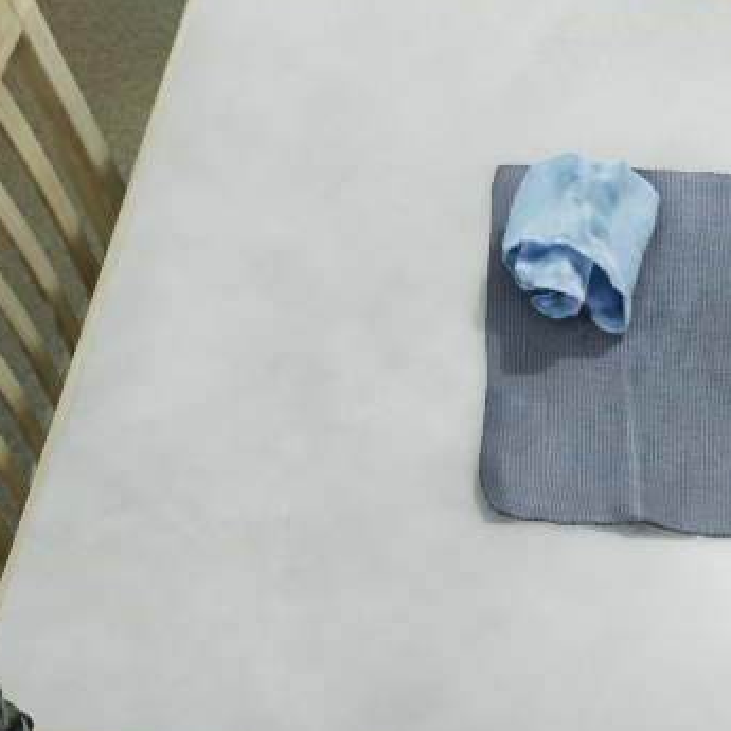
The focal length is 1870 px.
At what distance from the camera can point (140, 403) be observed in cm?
133.8

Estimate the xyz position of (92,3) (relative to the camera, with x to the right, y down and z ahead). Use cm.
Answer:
(-39.0, -51.8, 267.8)

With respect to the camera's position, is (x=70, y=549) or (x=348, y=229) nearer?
(x=70, y=549)

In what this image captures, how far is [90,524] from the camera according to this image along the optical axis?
128.0cm

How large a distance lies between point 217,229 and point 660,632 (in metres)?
0.464

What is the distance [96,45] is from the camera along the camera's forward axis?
262.7 centimetres

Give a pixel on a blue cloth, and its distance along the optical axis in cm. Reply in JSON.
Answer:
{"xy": [585, 263], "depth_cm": 135.1}

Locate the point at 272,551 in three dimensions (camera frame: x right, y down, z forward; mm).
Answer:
(-62, 125, 1265)

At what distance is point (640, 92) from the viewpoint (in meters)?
1.518

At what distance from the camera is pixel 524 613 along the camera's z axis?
1235 millimetres

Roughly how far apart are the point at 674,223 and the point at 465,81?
0.731 feet

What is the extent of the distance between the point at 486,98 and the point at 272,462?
389 mm

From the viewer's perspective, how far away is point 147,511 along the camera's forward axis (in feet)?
4.216

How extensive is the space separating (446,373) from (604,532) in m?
0.171

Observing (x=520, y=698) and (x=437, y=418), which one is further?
(x=437, y=418)

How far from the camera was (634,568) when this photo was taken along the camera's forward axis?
4.113 ft

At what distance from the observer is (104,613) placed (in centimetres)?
123.9
